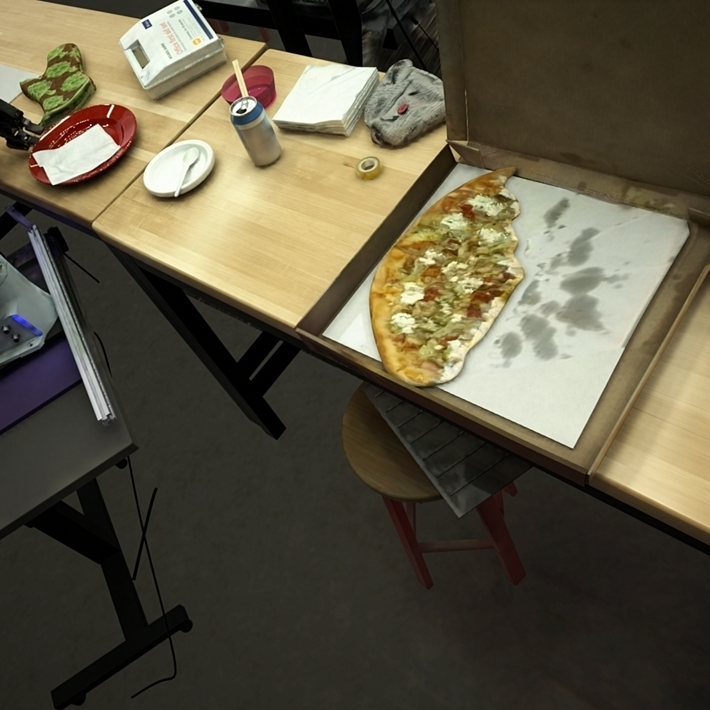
(1) More than 4 m between the camera and the red plate at <105, 114>? (Y/N)
Solution: N.
(2) In the actual world, the cardboard pizza box at <599, 109> is how far from the white napkin at <82, 157>?
Solution: My estimate is 1.10 m.
(3) How far from the camera would you say the white napkin at <82, 157> is?
Solution: Approximately 1.59 m.
(4) How far is the point at <363, 438> from me, looking through this camera?
Solution: The depth is 1.37 m.
